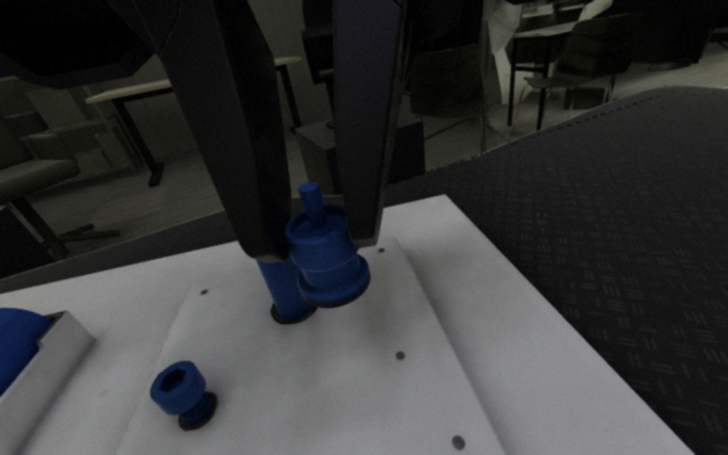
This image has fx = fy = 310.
**quick check: the small blue fastener at x=172, y=387 or the spot at pixel x=142, y=243 closer to cam?**
the small blue fastener at x=172, y=387

**For this image, determine the depth of the spot at pixel x=239, y=247. A rough figure will do. Say it as you would aloud.**
twenty centimetres

**Would the spot at pixel x=423, y=105 be farther from the viewpoint than the spot at pixel x=689, y=124? (yes/no)**
yes

**Depth-wise, which is further back, the spot at pixel x=297, y=431 or the spot at pixel x=204, y=305?**
the spot at pixel x=204, y=305

**What distance separates the spot at pixel x=710, y=334 from the camera? A rough figure will do. Say it as you would aloud.**
eleven centimetres

**Taking depth into account, what's the distance between the spot at pixel x=204, y=305 and the small blue fastener at x=172, y=387? A rough figure will do. Say it as you would aloud.**
five centimetres

